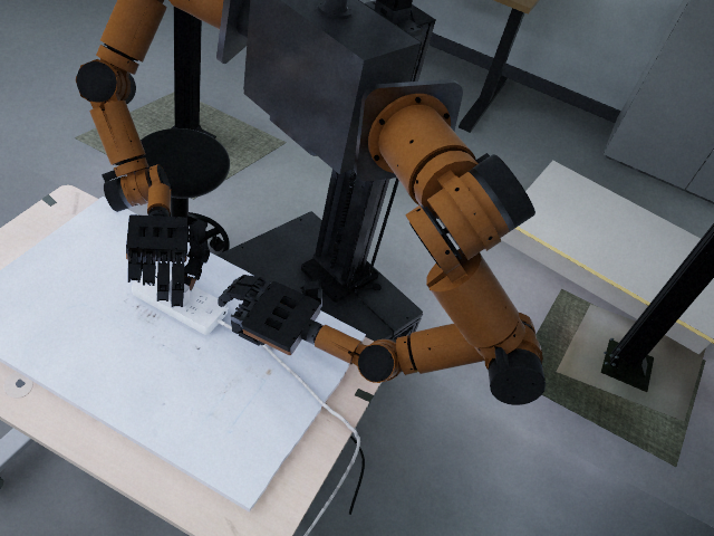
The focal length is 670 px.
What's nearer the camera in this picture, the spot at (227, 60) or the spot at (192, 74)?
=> the spot at (227, 60)
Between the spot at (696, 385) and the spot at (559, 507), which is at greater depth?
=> the spot at (696, 385)
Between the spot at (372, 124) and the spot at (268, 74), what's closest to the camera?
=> the spot at (372, 124)
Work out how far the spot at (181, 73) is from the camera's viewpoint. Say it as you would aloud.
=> nine feet
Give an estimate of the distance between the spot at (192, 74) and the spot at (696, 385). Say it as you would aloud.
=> eight feet
